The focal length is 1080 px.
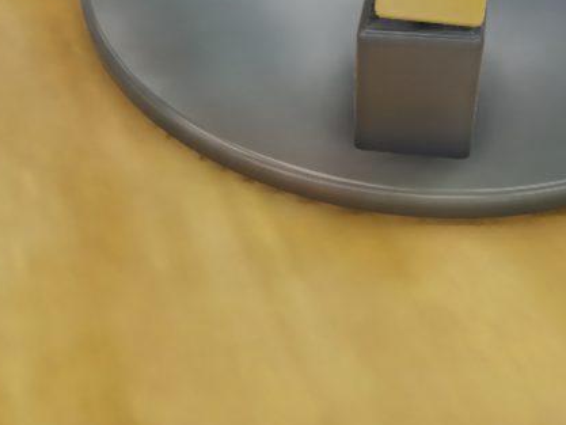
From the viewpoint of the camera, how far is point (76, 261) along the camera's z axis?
18.2cm

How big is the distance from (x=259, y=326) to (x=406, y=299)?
0.024m

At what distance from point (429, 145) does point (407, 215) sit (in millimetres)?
13

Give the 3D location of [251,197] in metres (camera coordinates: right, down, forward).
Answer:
(-0.005, -0.003, 0.191)

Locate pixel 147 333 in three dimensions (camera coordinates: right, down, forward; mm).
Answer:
(-21, 18, 173)

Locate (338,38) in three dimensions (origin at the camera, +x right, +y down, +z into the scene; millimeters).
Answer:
(11, -34, 209)

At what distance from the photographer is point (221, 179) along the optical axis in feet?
0.638

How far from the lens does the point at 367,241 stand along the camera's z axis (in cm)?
18.5

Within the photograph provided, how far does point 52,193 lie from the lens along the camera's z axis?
7.58 inches

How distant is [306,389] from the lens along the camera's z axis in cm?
16.6

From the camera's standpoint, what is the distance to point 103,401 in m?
0.165

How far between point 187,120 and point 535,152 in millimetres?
62

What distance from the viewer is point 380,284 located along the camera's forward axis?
0.178 meters

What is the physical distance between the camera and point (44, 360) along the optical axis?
6.68 inches

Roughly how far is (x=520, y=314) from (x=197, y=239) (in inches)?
2.16

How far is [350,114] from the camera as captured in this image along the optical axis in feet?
0.642
